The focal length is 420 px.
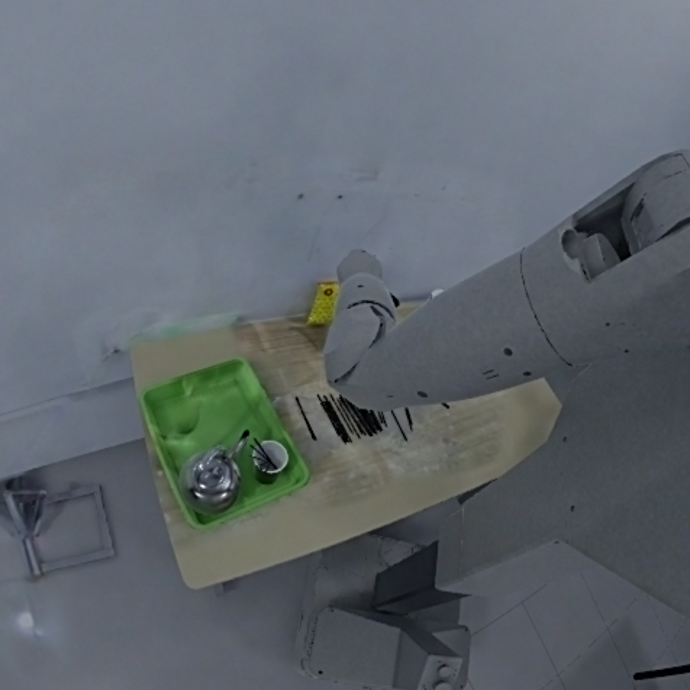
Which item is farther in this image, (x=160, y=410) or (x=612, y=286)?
(x=160, y=410)

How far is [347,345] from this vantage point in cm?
52.3

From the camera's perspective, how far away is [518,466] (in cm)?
61.1

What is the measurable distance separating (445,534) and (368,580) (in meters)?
0.531

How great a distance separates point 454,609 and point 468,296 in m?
1.241

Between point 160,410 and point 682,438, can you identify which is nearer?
point 682,438

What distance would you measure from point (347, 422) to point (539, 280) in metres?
0.765

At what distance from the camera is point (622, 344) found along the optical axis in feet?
0.881

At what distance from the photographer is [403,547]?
127.2 centimetres

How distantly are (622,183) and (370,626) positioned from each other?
109.0 cm

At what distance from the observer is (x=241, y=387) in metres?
0.989

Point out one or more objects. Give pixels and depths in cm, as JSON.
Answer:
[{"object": "metal stand", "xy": [21, 522], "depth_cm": 108.6}, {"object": "steel kettle", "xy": [192, 495], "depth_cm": 71.7}]

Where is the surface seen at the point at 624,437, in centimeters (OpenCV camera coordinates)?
(32.0, 9.8, 40.3)

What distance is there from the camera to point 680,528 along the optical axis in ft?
0.902

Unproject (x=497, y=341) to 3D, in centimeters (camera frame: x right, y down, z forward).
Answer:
(12.3, -0.5, 32.5)

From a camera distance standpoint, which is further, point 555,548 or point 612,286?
point 555,548

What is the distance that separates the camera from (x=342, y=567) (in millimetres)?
1181

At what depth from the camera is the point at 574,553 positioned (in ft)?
1.621
